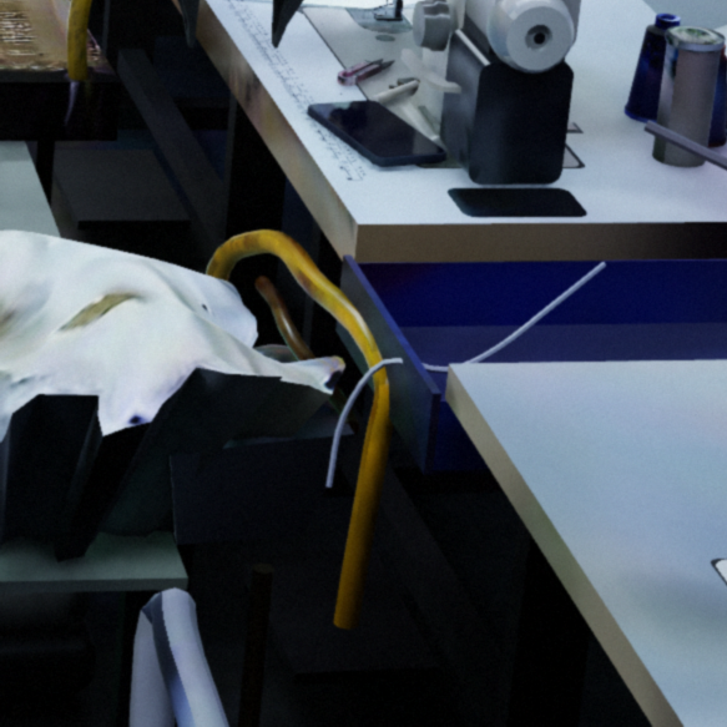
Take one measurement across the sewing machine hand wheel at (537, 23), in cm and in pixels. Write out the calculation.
True size ≈ 8.3 cm
Endpoints: (501, 59), (561, 0)
Size in the image = √((561 - 501)² + (59 - 0)²) = 84 px
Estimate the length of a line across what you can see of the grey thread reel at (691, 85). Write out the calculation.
True size ≈ 5.5 cm
Endpoints: (662, 80), (715, 89)
Size in the image = √((715 - 662)² + (89 - 80)²) = 54 px
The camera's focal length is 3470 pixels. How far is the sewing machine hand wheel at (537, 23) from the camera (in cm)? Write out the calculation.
Distance from the camera = focal length × true size / size in the image = 3470 × 8.3 / 84 = 342.9 cm
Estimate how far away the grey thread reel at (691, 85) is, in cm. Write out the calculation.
Distance from the camera = focal length × true size / size in the image = 3470 × 5.5 / 54 = 353.4 cm
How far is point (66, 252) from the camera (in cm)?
344.7
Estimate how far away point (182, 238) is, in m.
5.329
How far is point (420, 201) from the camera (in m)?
3.416
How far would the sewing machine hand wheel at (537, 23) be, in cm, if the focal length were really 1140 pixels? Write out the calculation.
Distance from the camera = focal length × true size / size in the image = 1140 × 8.3 / 84 = 112.6 cm
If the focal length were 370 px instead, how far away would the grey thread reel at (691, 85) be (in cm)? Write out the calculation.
Distance from the camera = focal length × true size / size in the image = 370 × 5.5 / 54 = 37.7 cm
